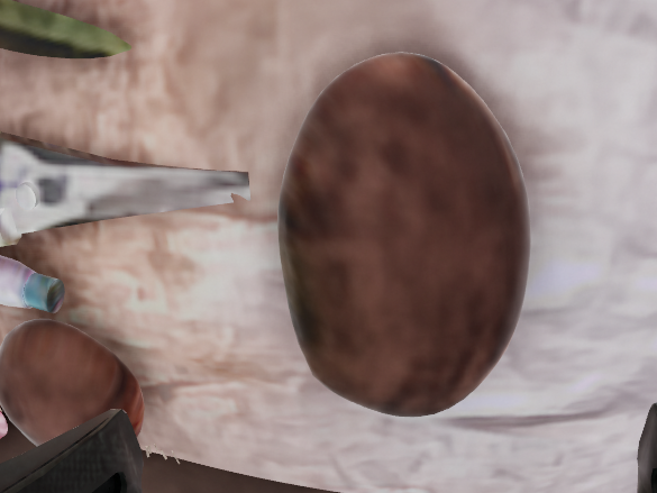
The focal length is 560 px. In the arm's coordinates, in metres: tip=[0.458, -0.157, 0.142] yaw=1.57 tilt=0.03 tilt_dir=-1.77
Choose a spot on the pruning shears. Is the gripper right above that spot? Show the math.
Pruning shears: at (40, 180)
Spot straight below the gripper: (391, 305)
Gap right in the picture ≈ -0.125 m
Gap up in the picture ≈ 0.022 m
Picture right, in the arm's axes = (cos(yaw), sin(yaw)) = (cos(1.57), sin(1.57)) = (0.001, 1.000)
Picture up, in the arm's axes = (-sin(yaw), cos(yaw)) = (-1.000, 0.001)
Move = gap right × picture right + gap up × picture up = -0.125 × (0.001, 1.000) + 0.022 × (-1.000, 0.001) = (-0.022, -0.125) m
Goal = tip + move = (0.458, -0.157) + (-0.022, -0.125) = (0.436, -0.282) m
Length of the move = √((-0.022)² + (-0.125)²) = 0.127 m
Lined up (within 0.02 m)? 0.127 ≥ 0.02, so no
